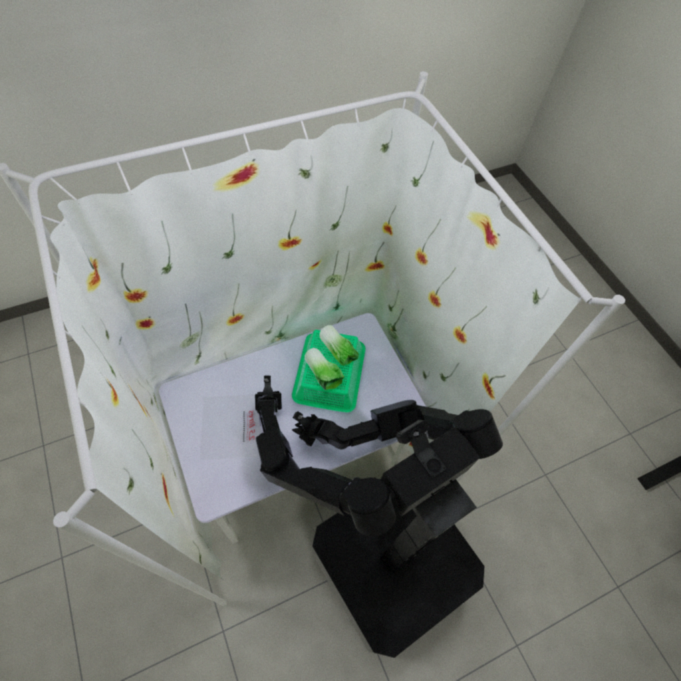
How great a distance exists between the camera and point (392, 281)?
6.610ft

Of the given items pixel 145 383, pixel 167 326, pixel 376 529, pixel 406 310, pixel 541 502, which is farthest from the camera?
pixel 541 502

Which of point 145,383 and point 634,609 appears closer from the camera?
point 145,383

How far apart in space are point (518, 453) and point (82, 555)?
7.473 ft

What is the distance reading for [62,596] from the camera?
7.629ft

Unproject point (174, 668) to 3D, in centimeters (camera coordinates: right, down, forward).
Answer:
(-72.2, 142.6, 220.9)

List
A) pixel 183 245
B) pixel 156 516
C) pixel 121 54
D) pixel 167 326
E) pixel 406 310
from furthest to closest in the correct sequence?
pixel 121 54
pixel 406 310
pixel 167 326
pixel 183 245
pixel 156 516

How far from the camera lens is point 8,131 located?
7.232 feet

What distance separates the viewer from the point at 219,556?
8.035ft

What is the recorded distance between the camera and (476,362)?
1.641m

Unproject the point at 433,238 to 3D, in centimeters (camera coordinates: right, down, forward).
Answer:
(29.4, -32.1, 159.7)

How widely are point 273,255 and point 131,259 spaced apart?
44.5 cm

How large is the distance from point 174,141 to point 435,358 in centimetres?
173.9

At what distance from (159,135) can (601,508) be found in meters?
2.963

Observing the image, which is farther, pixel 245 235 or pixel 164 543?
pixel 164 543

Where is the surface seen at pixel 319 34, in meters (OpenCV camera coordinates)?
(-0.101, -1.467, 2.437)

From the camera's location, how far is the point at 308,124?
9.278 feet

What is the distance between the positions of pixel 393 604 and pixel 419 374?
3.249 feet

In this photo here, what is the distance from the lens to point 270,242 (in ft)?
5.266

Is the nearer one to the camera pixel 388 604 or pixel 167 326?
pixel 167 326

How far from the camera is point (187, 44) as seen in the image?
2224 mm

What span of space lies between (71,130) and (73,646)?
7.556 feet

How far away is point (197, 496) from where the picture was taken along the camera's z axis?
6.132 ft
